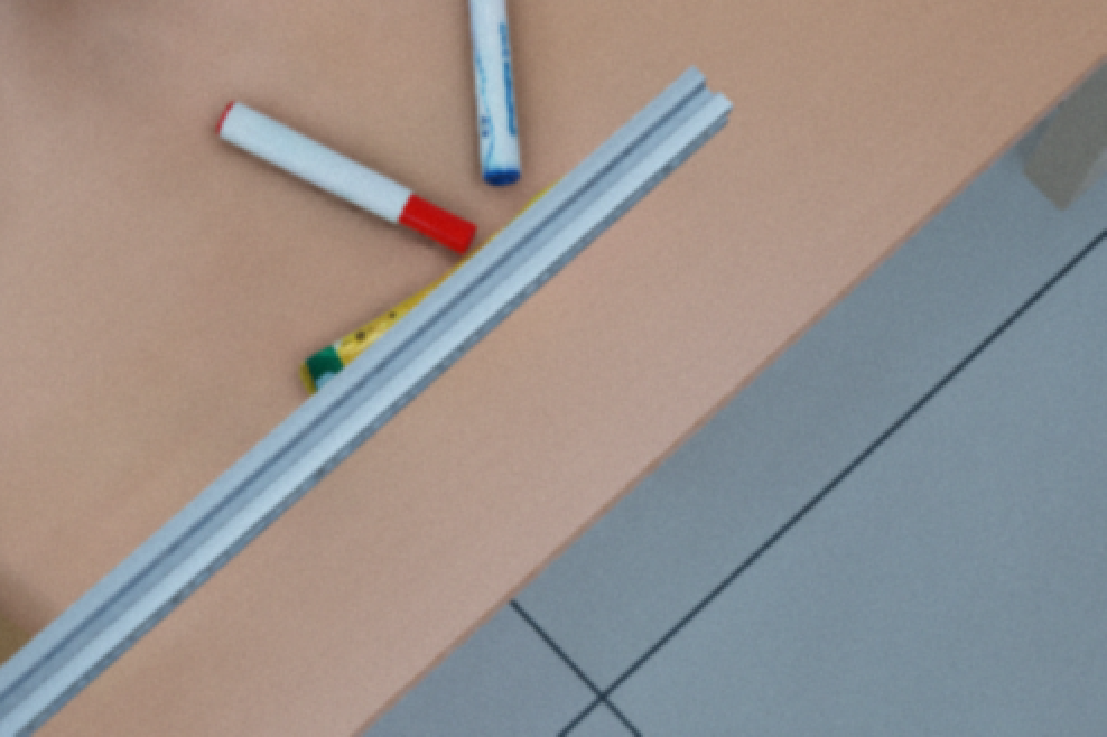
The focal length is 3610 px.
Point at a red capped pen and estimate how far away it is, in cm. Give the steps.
Pixel: (346, 184)
Endpoints: (222, 116), (402, 206)
Size in the image = sqrt((402 - 222)^2 + (206 - 116)^2) = 201 px
Real size: about 9.4 cm
Distance from the camera = focal length * real size / size in the image = 3610 * 9.4 / 201 = 168.8 cm
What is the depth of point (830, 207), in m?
1.699
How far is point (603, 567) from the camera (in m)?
2.392
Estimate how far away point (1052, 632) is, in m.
2.393
